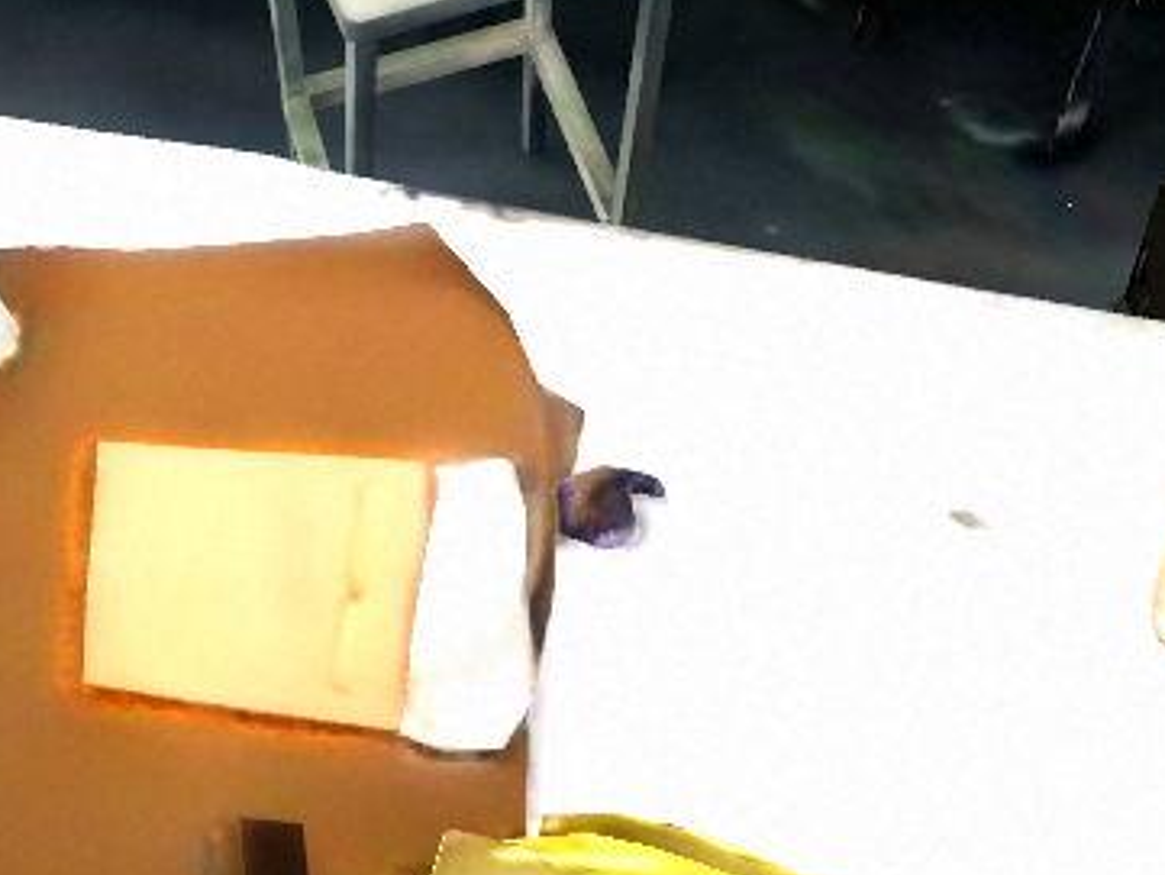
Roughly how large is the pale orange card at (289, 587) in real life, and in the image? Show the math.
Real span: about 20.2 cm
Edges: (87, 572), (419, 597)
Span in the image = sqrt((419 - 87)^2 + (597 - 572)^2) = 333 px
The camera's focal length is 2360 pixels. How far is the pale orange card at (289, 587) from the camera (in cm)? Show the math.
Depth = focal length * real span / span in the image = 2360 * 20.2 / 333 = 143.2 cm
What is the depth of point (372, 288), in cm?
154.5
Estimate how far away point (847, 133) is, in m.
2.590
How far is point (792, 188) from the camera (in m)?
2.559
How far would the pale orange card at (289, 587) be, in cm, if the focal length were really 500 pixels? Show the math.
Depth = focal length * real span / span in the image = 500 * 20.2 / 333 = 30.3 cm
